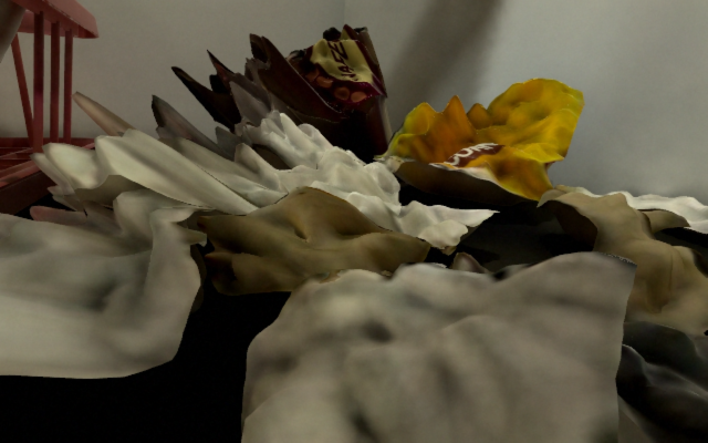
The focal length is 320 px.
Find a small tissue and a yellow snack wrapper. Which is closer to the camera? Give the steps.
Small tissue: at (438, 217), depth ≈ 14.4 cm
Yellow snack wrapper: at (446, 154), depth ≈ 22.5 cm
Compare the depths: 14.4 < 22.5
Answer: small tissue
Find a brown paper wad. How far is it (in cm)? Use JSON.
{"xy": [277, 240], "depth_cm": 8.9}
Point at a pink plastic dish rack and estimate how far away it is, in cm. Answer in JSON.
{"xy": [48, 11], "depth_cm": 19.3}
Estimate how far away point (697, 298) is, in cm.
9.3
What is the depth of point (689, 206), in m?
0.170
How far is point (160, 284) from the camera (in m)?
0.067
